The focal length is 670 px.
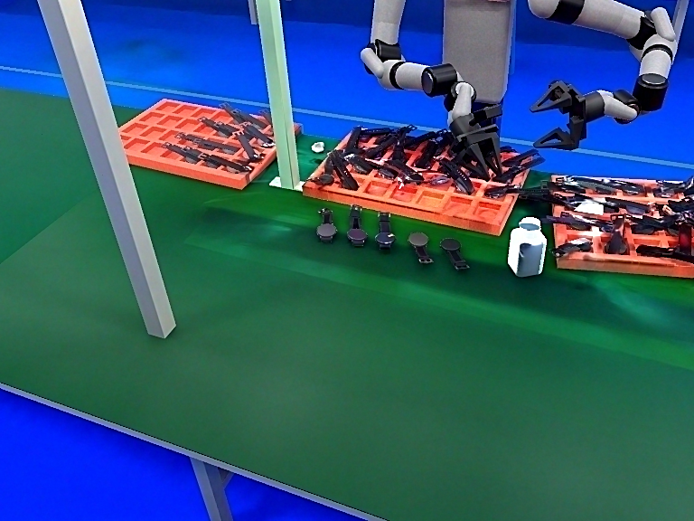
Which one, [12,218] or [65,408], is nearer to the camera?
[65,408]

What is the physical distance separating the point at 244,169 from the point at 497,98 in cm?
70.2

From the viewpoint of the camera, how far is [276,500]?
6.000ft

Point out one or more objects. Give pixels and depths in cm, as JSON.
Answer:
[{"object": "pale green post", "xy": [270, 9], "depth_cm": 141.9}, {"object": "dark wristwatch", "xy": [385, 244], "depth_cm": 146.9}, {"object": "white bottle", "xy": [521, 263], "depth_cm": 136.3}, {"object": "orange tray", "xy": [166, 131], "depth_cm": 193.5}]

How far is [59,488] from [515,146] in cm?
245.7

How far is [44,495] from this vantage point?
1.88 m

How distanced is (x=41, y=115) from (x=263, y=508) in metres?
1.40

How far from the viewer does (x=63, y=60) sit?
96.4cm

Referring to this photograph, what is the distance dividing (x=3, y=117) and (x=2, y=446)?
102.9 cm

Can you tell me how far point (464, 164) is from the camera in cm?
138.8

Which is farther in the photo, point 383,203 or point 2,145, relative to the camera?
point 2,145

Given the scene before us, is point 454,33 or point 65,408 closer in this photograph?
point 65,408

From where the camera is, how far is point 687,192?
1552mm

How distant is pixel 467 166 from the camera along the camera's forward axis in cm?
138.7

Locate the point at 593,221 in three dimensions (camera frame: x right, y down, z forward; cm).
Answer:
(53.9, -8.6, 146.4)

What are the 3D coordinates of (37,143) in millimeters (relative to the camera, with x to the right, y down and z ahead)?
(-918, -347, 1983)

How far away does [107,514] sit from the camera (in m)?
1.82

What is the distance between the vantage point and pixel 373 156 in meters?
1.75
